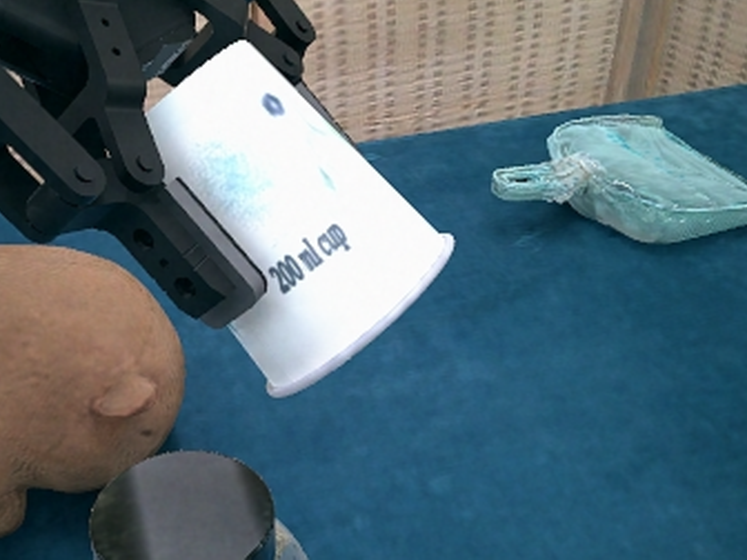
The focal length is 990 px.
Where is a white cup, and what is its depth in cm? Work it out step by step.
Pixel: (303, 227)
Edge pixels: (153, 108), (380, 334)
Size in pixels = √((380 − 153)² + (334 − 108)²) = 320 px
True size ≈ 8.2 cm
Distance from the camera = focal length × true size / size in pixels = 990 × 8.2 / 320 = 25.4 cm
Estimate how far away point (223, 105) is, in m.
0.26
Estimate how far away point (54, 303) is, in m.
0.43
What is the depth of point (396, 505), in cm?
47.1
